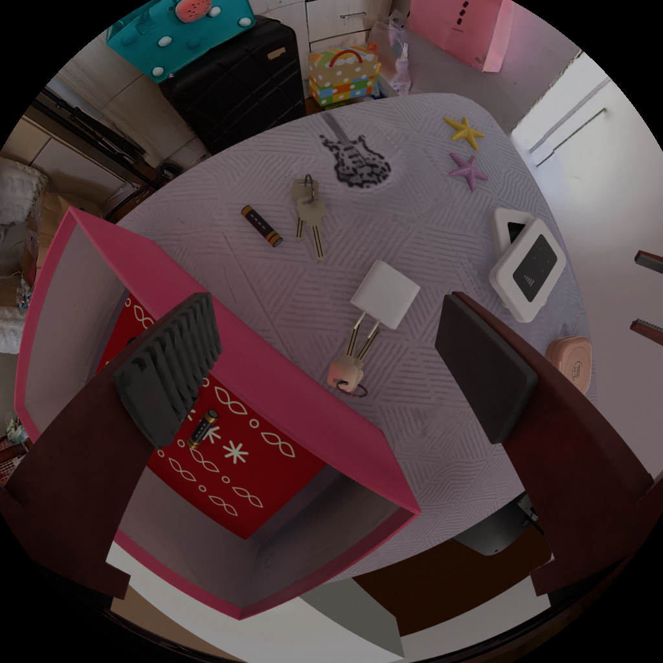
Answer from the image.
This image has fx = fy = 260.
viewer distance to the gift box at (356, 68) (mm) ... 572
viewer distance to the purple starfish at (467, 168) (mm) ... 190
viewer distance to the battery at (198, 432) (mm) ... 189
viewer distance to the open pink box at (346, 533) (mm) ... 131
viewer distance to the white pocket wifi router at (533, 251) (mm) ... 175
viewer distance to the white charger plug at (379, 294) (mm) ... 183
